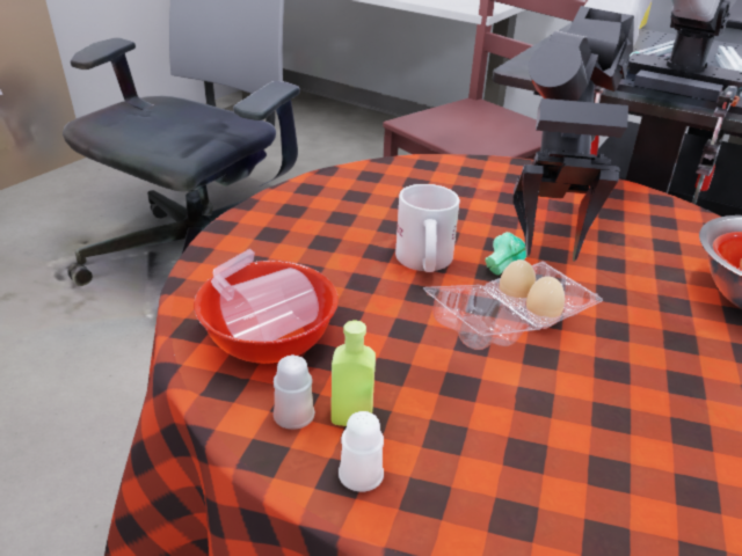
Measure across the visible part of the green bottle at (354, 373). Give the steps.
True span ≈ 4.2 cm
Edge pixels: (331, 373), (374, 373)
Span in pixels = 374 − 331 = 43 px
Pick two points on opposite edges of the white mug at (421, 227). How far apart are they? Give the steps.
True span ≈ 8.0 cm
Edge pixels: (397, 226), (456, 229)
Span in pixels = √((456 − 397)² + (229 − 226)²) = 59 px
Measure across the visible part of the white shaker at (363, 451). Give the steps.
True span ≈ 3.6 cm
Edge pixels: (342, 451), (382, 451)
Span in pixels = 382 − 342 = 40 px
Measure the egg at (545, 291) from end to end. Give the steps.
True span ≈ 4.7 cm
Edge pixels: (545, 277), (545, 316)
Span in pixels = 316 − 277 = 39 px
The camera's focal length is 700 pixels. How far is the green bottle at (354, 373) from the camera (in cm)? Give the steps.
Distance from the camera = focal length × true span / span in pixels = 700 × 4.2 / 43 = 68.4 cm
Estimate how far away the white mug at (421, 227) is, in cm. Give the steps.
Distance from the camera = focal length × true span / span in pixels = 700 × 8.0 / 59 = 94.9 cm
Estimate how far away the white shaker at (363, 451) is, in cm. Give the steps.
Distance from the camera = focal length × true span / span in pixels = 700 × 3.6 / 40 = 63.0 cm
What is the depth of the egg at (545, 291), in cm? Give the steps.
Distance from the camera = focal length × true span / span in pixels = 700 × 4.7 / 39 = 84.4 cm
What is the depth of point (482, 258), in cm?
100.6
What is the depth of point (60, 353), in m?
1.915
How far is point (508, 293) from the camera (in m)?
0.880
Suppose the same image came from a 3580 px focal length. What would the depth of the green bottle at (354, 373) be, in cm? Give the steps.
Distance from the camera = focal length × true span / span in pixels = 3580 × 4.2 / 43 = 349.7 cm
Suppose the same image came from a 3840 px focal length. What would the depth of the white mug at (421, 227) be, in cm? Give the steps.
Distance from the camera = focal length × true span / span in pixels = 3840 × 8.0 / 59 = 520.7 cm
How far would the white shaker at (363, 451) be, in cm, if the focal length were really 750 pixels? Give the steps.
Distance from the camera = focal length × true span / span in pixels = 750 × 3.6 / 40 = 67.5 cm
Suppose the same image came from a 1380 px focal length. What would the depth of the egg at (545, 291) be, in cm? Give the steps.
Distance from the camera = focal length × true span / span in pixels = 1380 × 4.7 / 39 = 166.3 cm
